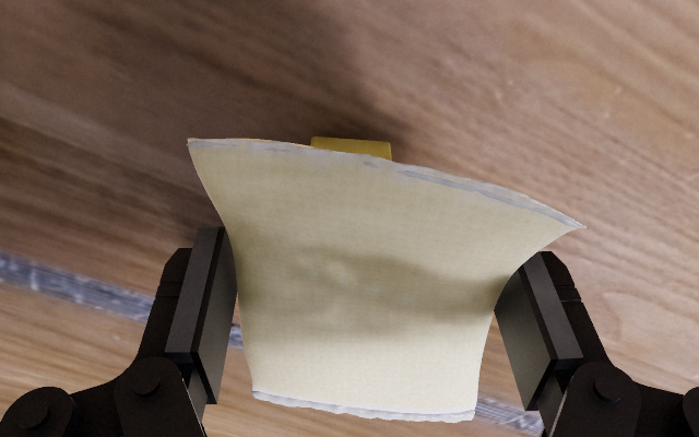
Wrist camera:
What depth would a depth sensor at the camera report for pixel column 402, row 226?
[A] 0.027 m
[B] 0.105 m
[C] 0.053 m

[B] 0.105 m

Need depth of pixel column 317, row 141 from the camera.
[A] 0.168 m
[B] 0.097 m

[A] 0.168 m

If I'm looking through this camera, how far away is pixel column 92, row 254?
[A] 0.100 m
[B] 0.207 m

[B] 0.207 m

For pixel column 335, row 217 and pixel column 297, row 287, which is farther from the camera?
[A] pixel column 335, row 217
[B] pixel column 297, row 287

[B] pixel column 297, row 287

Camera distance of pixel column 336, row 334?
[A] 0.141 m
[B] 0.065 m
[C] 0.096 m

[A] 0.141 m

